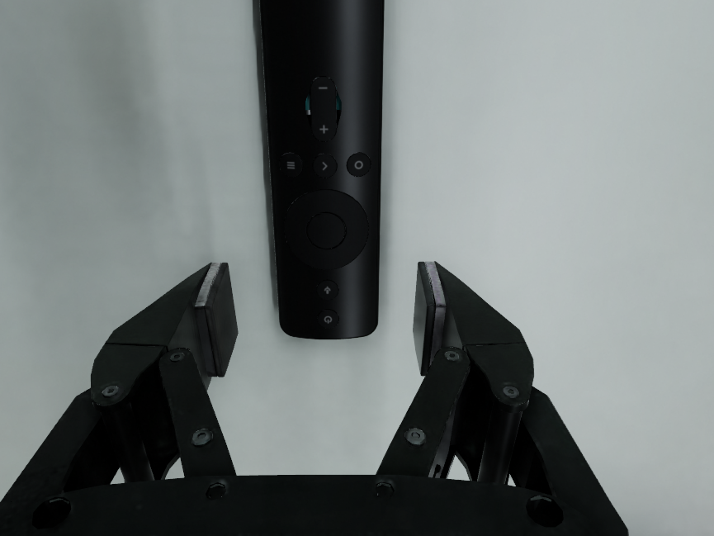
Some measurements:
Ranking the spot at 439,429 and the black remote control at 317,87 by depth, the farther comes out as the black remote control at 317,87.
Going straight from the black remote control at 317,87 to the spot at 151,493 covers 122 mm.
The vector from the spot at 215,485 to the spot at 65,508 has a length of 22 mm.
